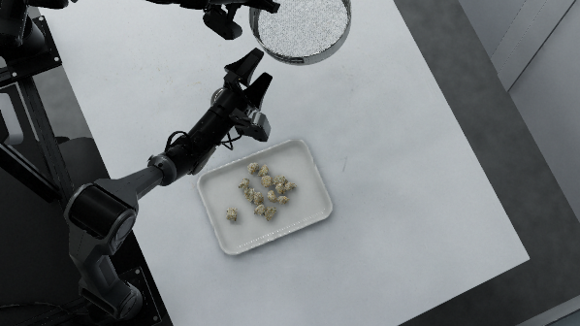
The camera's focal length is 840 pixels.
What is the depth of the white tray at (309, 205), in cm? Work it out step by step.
Physical size ≈ 25.5 cm
Edges: (209, 218), (319, 174)
Size in the image = √((319 − 209)² + (218 − 174)²) = 118 px
Depth = focal length × physical size ÷ size in the image = 840 × 25.5 ÷ 118 = 181.5 cm
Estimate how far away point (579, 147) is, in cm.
244.6
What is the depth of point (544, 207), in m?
2.675
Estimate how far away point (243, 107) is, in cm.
160.3
